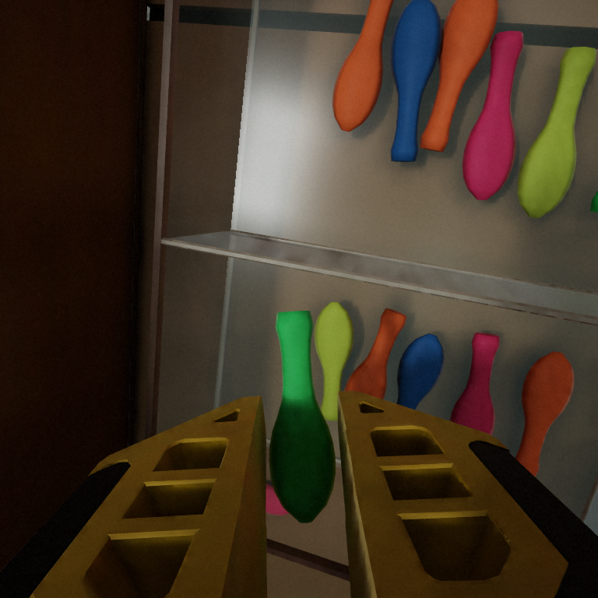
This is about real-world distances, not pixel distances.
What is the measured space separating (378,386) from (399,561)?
0.11 m

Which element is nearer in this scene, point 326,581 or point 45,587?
point 45,587

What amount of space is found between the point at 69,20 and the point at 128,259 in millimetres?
85

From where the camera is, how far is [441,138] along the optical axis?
0.412 feet

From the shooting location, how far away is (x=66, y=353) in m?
0.15

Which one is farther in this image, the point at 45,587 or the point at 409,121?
the point at 409,121

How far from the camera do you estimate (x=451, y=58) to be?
0.397ft

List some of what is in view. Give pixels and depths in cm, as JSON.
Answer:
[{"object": "orange balloon", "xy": [473, 16], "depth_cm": 11.6}, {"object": "lime-green balloon", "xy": [330, 325], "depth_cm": 14.9}, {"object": "green balloon", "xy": [289, 452], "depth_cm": 8.9}, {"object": "pink balloon", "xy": [467, 406], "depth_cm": 14.3}]

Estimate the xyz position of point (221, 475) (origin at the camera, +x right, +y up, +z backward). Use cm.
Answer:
(-1.2, -2.7, -6.1)

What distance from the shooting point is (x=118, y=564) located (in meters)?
0.05

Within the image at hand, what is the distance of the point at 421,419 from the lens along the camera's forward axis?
0.247 ft

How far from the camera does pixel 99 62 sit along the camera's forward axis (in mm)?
137

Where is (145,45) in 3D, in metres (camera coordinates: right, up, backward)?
(-0.059, 0.097, -0.152)

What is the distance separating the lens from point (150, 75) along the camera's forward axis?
15.7cm

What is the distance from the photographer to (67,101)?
12.9 cm

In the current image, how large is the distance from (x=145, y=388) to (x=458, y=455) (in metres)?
0.16

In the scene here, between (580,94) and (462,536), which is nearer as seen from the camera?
(462,536)

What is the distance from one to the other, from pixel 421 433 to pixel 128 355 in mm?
152
